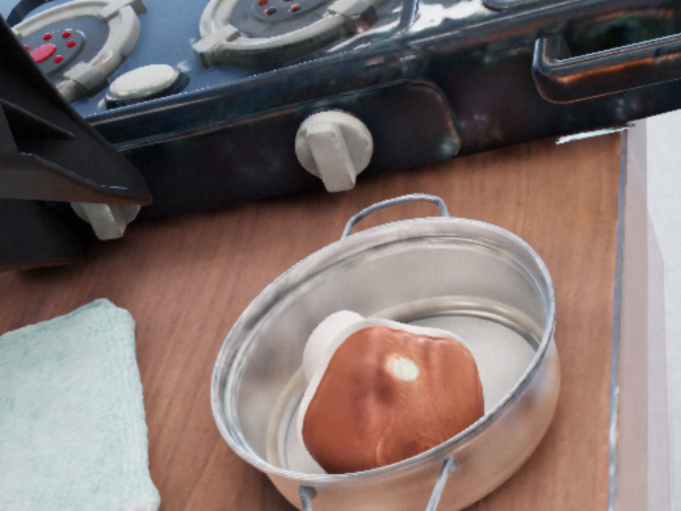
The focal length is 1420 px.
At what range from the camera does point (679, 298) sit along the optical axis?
1450mm

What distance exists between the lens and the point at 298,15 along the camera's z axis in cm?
51.8

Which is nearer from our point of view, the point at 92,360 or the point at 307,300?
the point at 307,300

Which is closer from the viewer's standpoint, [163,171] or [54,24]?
[163,171]

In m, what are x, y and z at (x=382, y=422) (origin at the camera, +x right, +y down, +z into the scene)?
(0.010, 0.041, 0.349)

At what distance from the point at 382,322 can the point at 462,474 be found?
0.043 meters

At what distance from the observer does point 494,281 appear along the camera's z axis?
0.415m

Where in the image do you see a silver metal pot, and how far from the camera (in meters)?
[263,381], 0.416 meters

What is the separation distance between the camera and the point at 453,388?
0.356 metres

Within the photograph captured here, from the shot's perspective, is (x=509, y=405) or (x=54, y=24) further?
(x=54, y=24)

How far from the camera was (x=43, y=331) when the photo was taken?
0.492 m

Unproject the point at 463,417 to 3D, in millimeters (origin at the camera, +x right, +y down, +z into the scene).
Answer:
(31, 40, 356)

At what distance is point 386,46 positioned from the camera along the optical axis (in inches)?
18.84

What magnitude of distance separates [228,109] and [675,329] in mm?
1004

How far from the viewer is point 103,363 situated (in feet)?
1.508

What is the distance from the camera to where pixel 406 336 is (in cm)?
36.1

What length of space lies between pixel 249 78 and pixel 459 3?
0.254ft

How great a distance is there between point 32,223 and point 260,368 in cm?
14.4
